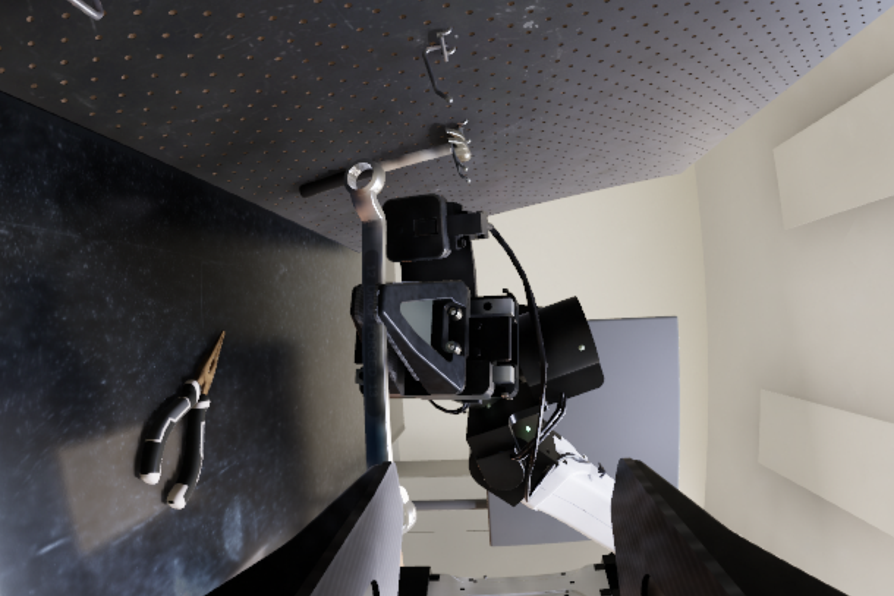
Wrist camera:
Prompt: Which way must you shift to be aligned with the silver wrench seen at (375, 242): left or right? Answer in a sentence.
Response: To line up with the silver wrench seen at (375, 242), the gripper must shift left.

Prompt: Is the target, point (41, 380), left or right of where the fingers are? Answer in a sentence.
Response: From the hand's current position, point (41, 380) is to the left.

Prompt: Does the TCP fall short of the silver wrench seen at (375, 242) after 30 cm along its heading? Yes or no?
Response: No.

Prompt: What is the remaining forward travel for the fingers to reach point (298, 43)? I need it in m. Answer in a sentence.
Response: In the gripper's forward direction, the gap from the tips to point (298, 43) measures 0.209 m.

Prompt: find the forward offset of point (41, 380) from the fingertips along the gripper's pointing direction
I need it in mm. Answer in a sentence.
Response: The gripper's remaining advance to be level with point (41, 380) is 85 mm.

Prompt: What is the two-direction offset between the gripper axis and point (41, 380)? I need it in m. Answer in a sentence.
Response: In gripper coordinates, pointing the fingers straight at point (41, 380) calls for a shift of 0.245 m to the left and 0.032 m down.

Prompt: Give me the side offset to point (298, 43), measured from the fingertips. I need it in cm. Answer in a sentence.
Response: I need to move sideways to line up with point (298, 43), and the move is 11.2 cm to the left.

